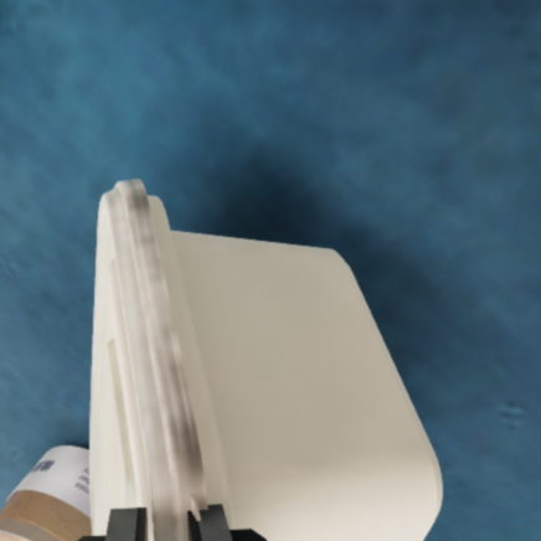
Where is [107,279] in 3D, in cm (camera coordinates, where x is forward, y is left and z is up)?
(21.6, 4.5, -0.3)

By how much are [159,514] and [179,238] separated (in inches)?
3.39

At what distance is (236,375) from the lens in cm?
18.2

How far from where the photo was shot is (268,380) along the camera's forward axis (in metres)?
0.184

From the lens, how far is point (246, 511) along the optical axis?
6.31 inches

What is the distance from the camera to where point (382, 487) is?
17.4 cm

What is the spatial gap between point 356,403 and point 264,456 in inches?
1.17

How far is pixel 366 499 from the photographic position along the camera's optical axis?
172mm

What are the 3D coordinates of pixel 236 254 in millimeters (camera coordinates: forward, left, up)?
(214, 9, 4)

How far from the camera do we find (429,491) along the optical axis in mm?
179

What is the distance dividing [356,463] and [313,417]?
14 millimetres

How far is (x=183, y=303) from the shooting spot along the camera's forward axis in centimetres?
18.1

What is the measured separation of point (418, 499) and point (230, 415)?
0.045 metres

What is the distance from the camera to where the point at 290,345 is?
19.5 centimetres

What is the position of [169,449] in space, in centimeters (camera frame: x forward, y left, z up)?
(14.8, 1.9, -3.4)

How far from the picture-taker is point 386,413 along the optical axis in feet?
0.616
